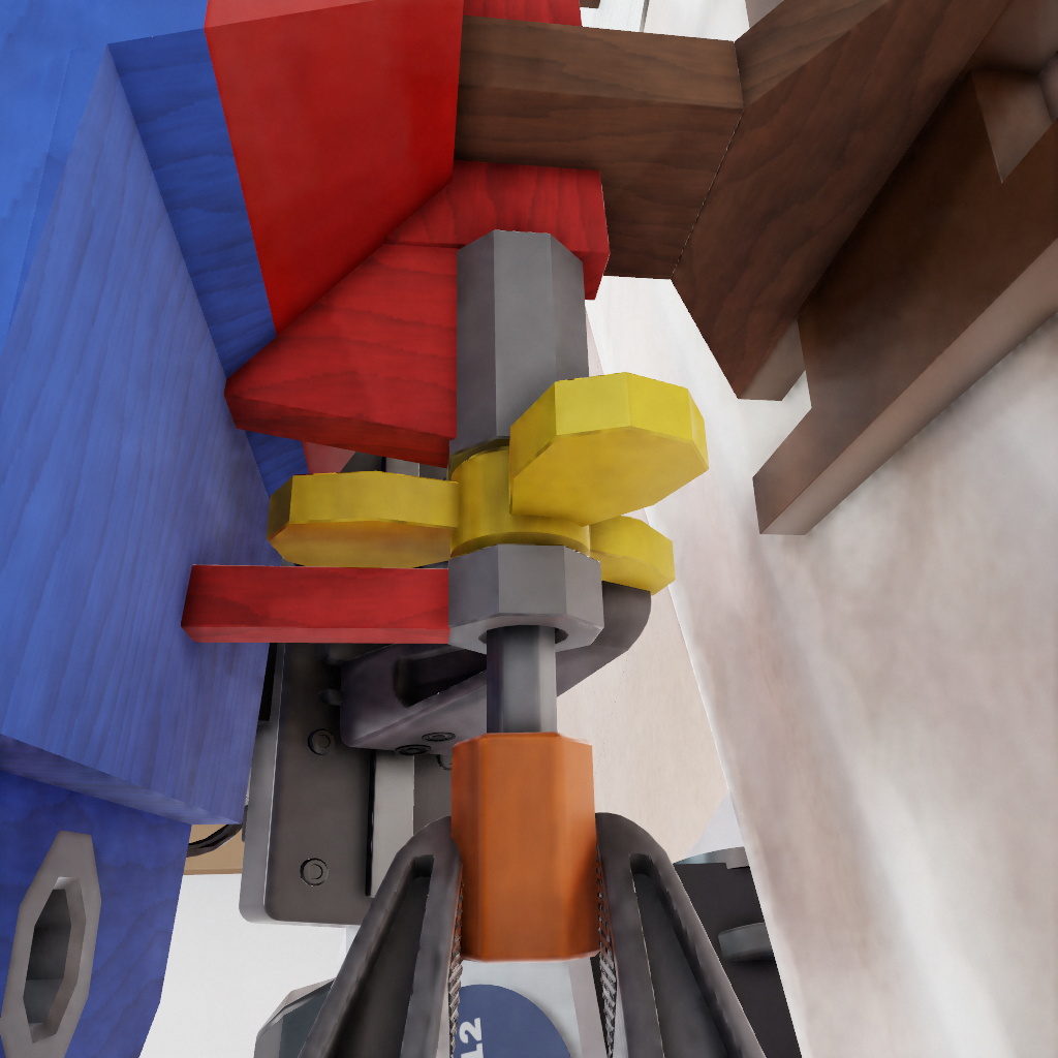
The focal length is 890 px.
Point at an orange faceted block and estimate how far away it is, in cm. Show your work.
Pixel: (540, 894)
Endpoints: (451, 797), (593, 791)
Size in pixels = sqrt((593 - 451)^2 + (797 - 791)^2) = 142 px
Physical size: about 1.7 cm
Depth = focal length * physical size / size in pixels = 890 * 1.7 / 142 = 10.7 cm
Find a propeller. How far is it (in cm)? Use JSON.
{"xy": [594, 461], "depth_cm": 9.9}
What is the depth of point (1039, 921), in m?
0.122
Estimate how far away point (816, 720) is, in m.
0.192
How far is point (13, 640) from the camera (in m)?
0.065
